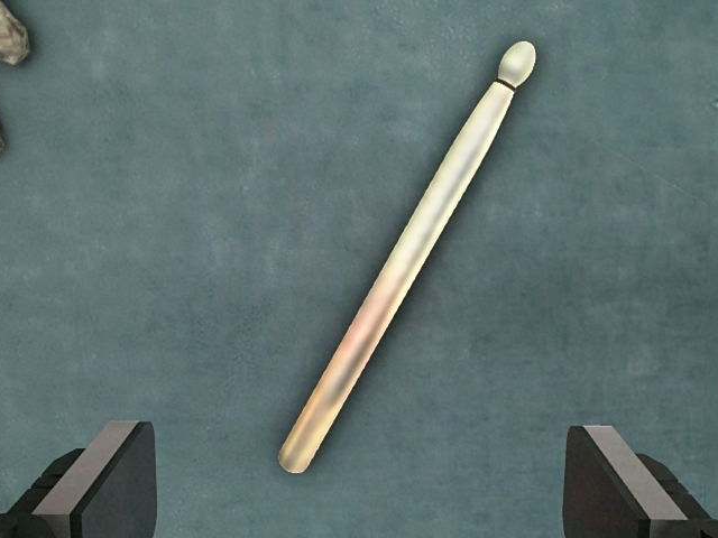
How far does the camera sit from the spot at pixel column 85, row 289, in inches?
Roughly 16.5 inches from the viewpoint.
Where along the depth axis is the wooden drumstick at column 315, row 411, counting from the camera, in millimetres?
410 millimetres or so.
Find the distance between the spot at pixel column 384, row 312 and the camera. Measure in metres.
Looks like 0.400 metres.
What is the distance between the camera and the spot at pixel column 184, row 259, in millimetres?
Roughly 415 millimetres from the viewpoint.
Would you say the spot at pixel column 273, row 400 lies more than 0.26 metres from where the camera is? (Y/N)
Y
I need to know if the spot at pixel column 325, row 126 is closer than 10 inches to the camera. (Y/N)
N
